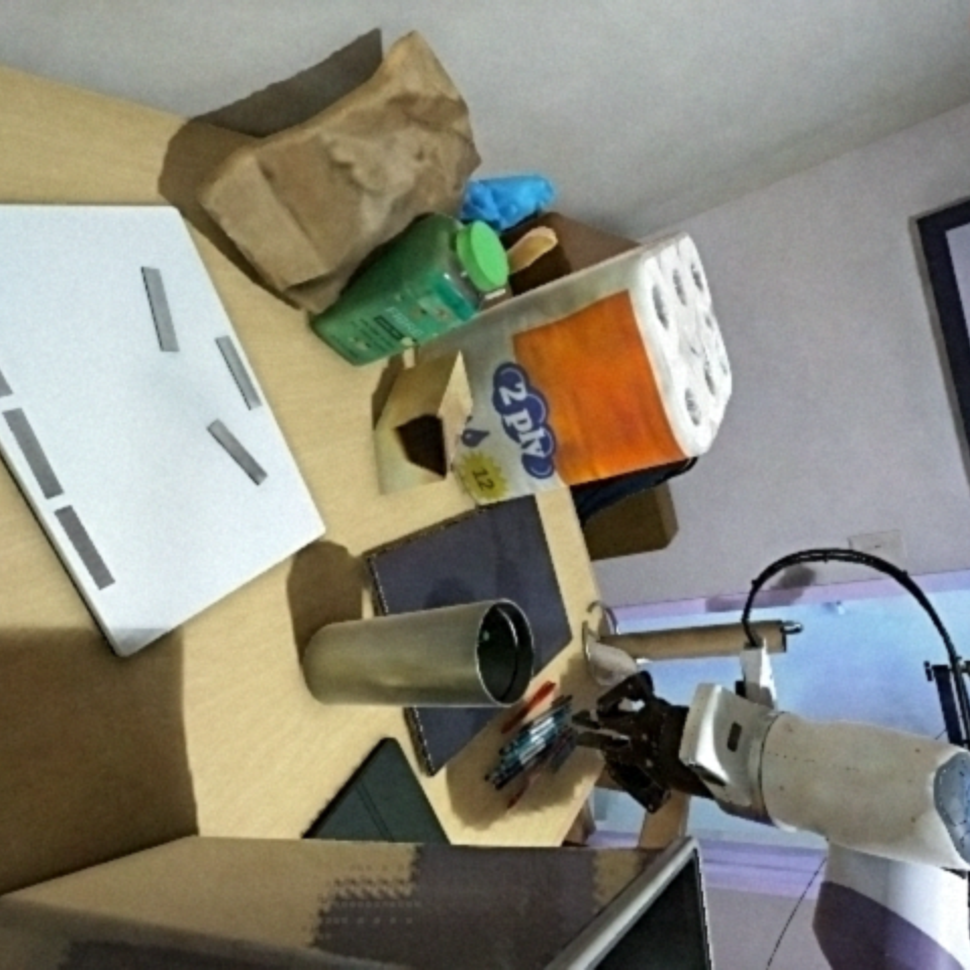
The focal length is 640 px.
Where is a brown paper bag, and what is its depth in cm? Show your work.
Location: (344, 221)
Edge pixels: (244, 254), (464, 102)
Span in the image = sqrt((464 - 244)^2 + (254 - 102)^2) = 267 px
Physical span ≈ 23.1 cm
Distance = focal length * physical span / span in the image = 640 * 23.1 / 267 = 55.4 cm
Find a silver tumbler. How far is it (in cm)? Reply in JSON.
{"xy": [378, 661], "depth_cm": 50.0}
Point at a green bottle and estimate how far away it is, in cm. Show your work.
Location: (425, 281)
Edge pixels: (376, 265), (436, 336)
Span in the image = sqrt((436 - 376)^2 + (336 - 265)^2) = 93 px
Physical span ≈ 8.4 cm
Distance = focal length * physical span / span in the image = 640 * 8.4 / 93 = 57.8 cm
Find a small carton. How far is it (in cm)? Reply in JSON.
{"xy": [423, 429], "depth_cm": 64.4}
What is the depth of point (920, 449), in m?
1.466
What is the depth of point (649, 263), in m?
0.656
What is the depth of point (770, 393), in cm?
158.2
